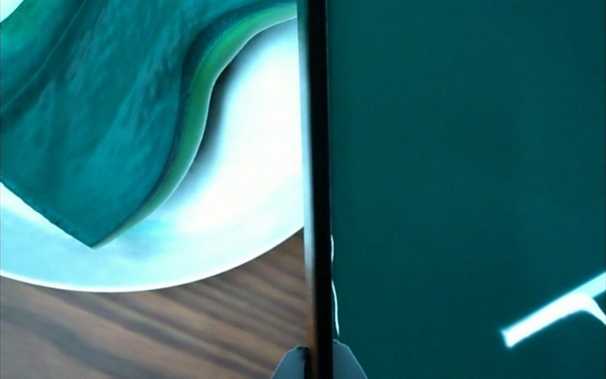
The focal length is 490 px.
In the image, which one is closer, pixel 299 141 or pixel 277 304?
pixel 299 141

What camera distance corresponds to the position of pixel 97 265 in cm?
16.4

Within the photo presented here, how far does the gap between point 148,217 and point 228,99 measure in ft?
0.165

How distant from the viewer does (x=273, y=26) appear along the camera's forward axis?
16.9cm

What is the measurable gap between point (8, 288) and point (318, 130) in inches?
7.17

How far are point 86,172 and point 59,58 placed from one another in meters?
0.030

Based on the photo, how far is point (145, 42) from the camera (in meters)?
0.133

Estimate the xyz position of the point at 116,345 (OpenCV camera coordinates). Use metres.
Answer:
(-0.076, 0.064, 0.202)

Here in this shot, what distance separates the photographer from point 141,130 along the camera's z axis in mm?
134

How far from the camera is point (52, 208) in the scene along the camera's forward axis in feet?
0.429

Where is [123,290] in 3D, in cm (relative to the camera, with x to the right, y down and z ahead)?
(-5.8, 3.2, 15.8)

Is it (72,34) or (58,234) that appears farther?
(58,234)

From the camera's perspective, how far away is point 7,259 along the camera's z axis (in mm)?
154

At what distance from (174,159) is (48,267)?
59 mm

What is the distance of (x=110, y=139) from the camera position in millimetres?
133

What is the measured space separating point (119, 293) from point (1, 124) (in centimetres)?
9.2

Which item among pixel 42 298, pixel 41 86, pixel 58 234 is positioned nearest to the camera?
pixel 41 86

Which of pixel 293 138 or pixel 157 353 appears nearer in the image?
pixel 293 138

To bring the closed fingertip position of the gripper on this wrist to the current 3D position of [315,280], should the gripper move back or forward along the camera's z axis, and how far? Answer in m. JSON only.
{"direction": "back", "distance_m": 0.033}

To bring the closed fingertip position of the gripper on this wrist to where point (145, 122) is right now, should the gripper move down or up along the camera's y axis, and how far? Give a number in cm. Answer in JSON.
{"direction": "up", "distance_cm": 5.3}

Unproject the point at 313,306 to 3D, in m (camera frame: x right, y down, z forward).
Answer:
(0.001, 0.015, 0.062)

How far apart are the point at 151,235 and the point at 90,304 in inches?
1.88

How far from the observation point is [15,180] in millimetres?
129

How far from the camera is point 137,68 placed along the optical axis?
134 millimetres

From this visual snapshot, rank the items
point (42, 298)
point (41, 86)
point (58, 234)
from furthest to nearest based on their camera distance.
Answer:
point (42, 298), point (58, 234), point (41, 86)

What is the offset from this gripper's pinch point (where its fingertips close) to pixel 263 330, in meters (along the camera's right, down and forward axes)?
(-0.020, 0.026, 0.121)

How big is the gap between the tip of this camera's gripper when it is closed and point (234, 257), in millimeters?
78
